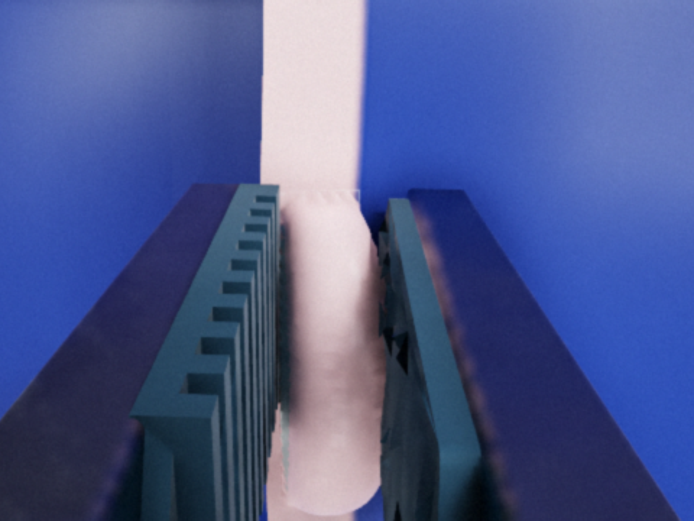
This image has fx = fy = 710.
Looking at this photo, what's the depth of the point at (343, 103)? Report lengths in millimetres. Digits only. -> 72
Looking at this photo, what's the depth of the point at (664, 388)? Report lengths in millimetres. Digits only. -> 82
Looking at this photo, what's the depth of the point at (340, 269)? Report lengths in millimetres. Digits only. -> 65
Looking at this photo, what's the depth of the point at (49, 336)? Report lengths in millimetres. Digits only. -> 215
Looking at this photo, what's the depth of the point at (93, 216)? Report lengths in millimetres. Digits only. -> 216
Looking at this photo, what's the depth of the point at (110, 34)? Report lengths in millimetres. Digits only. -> 213
